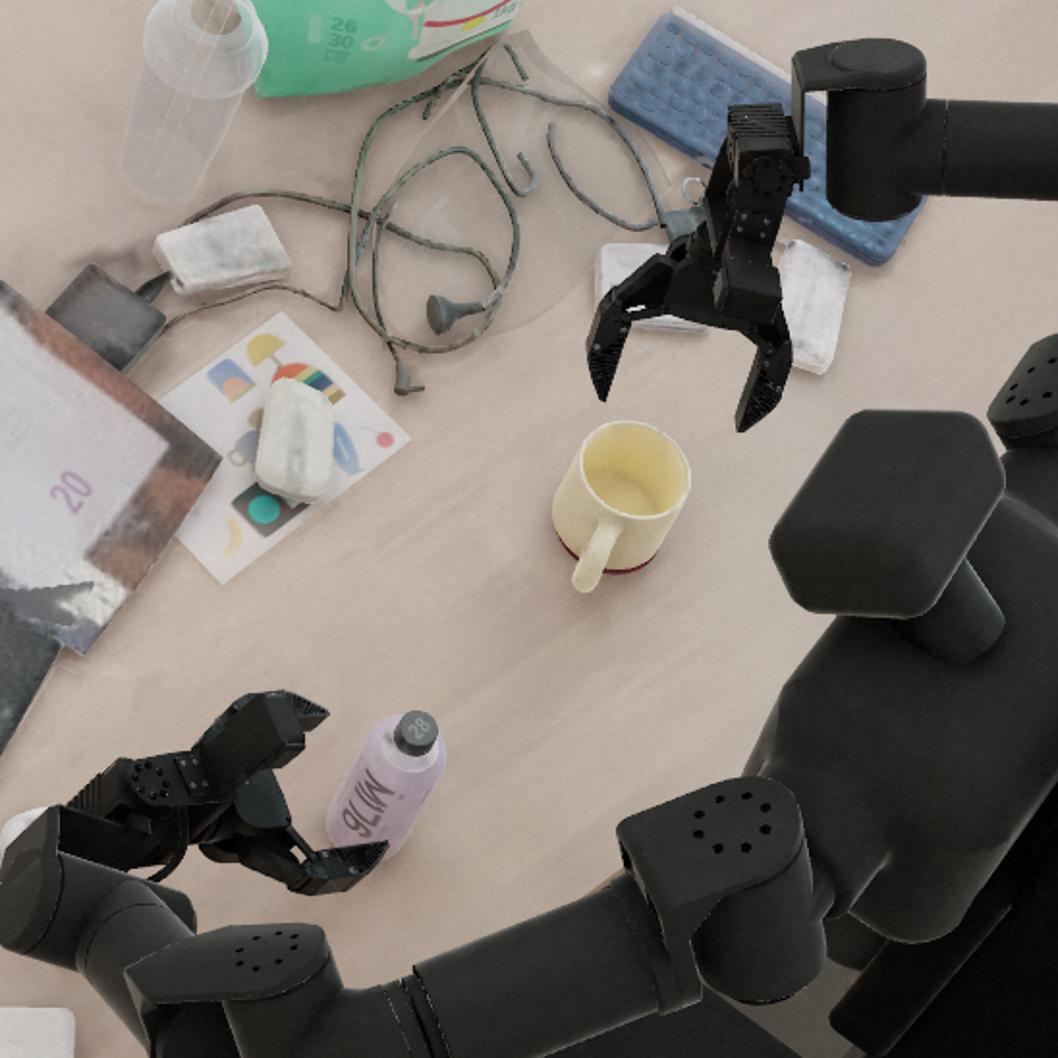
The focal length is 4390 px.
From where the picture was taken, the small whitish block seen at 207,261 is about 355 centimetres away.
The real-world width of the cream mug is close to 9 centimetres.
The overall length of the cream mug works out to 15 centimetres.
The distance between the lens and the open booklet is 341 centimetres.
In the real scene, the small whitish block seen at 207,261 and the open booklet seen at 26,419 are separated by 23 centimetres, point to point.
